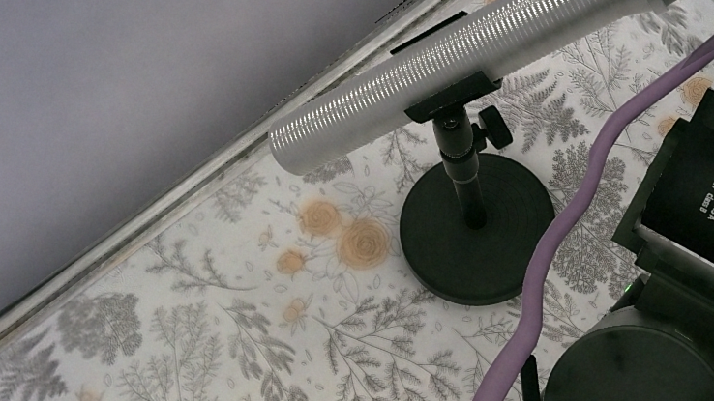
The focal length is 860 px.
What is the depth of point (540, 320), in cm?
25.9
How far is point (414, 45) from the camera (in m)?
0.43
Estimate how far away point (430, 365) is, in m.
0.60
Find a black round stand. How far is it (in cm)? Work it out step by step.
Location: (482, 251)
Edge pixels: (399, 222), (530, 170)
Span in pixels = √((530 - 399)² + (222 - 170)²) = 141 px
Actual span ≈ 10.3 cm
Depth = focal length · actual span / span in pixels = 860 · 10.3 / 141 = 62.8 cm
